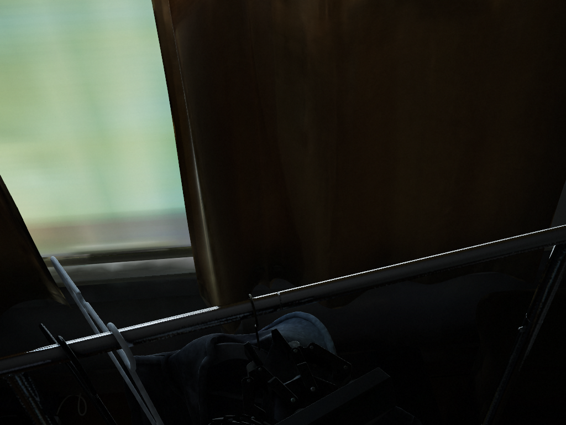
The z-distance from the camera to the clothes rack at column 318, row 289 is 2.6 feet.
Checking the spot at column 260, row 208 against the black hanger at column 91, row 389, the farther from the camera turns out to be the spot at column 260, row 208.
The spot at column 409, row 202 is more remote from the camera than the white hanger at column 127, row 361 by 2.9 feet.
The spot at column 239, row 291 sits 5.9 feet from the camera.
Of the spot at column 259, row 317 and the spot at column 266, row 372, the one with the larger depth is the spot at column 259, row 317.
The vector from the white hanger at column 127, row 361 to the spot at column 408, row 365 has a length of 4.6 feet.
